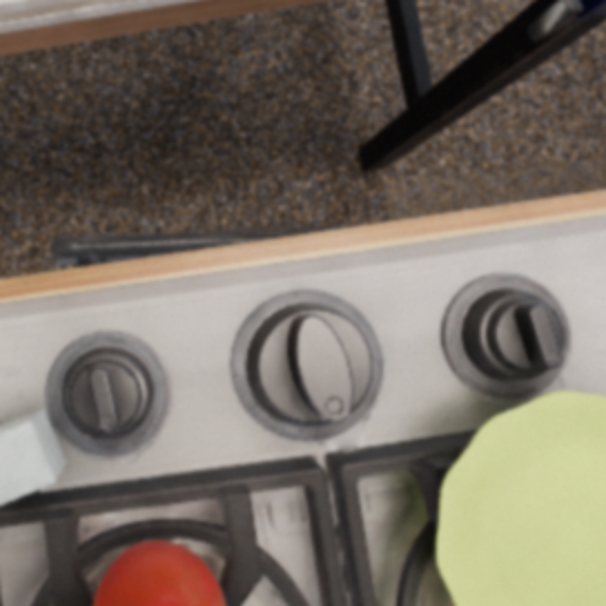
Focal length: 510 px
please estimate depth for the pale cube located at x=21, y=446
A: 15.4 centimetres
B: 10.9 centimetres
A
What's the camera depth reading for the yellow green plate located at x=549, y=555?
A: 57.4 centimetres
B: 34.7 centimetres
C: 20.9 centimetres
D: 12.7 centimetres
C
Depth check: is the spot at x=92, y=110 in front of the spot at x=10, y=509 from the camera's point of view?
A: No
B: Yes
A
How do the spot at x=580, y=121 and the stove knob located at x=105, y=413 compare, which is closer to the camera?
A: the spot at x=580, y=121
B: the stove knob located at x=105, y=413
B
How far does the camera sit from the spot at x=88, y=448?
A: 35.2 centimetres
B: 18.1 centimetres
B
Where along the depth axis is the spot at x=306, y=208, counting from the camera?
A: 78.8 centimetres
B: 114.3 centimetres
A
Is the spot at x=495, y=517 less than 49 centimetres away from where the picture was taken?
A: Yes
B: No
A
